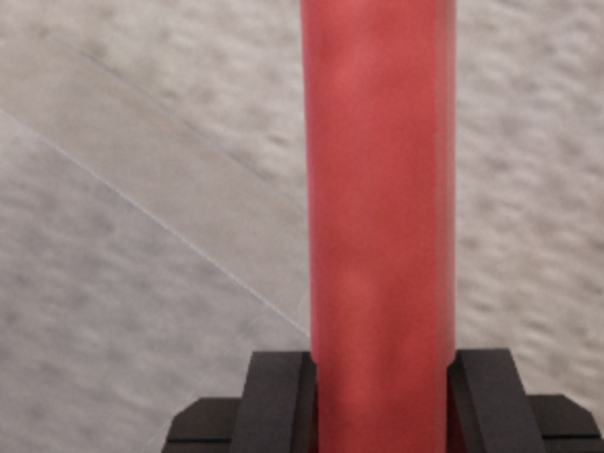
Tell me the distance between the camera and pixel column 447, row 135. Use mm.
138 mm
In this photo, does pixel column 454, row 319 lie less than 310 mm from the point the shot was taken from? True or false?
True
In three-dimensional space, how far apart are pixel column 590, row 441 and pixel column 514, row 25 (mm)?
153 mm
What's the depth to pixel column 474, row 358 (mm)?
149 mm
